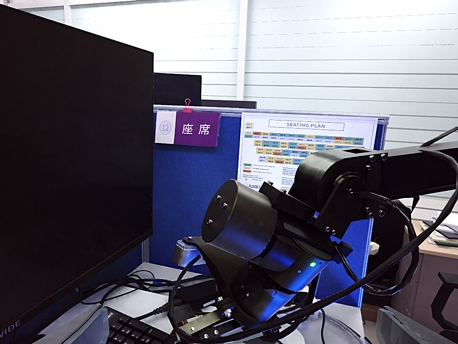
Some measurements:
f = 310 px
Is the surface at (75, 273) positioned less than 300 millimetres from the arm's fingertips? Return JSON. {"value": false}
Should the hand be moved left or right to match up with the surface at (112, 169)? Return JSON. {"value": "left"}
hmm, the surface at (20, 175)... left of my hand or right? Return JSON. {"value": "left"}
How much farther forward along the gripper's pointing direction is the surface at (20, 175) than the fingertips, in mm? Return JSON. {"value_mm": 246}
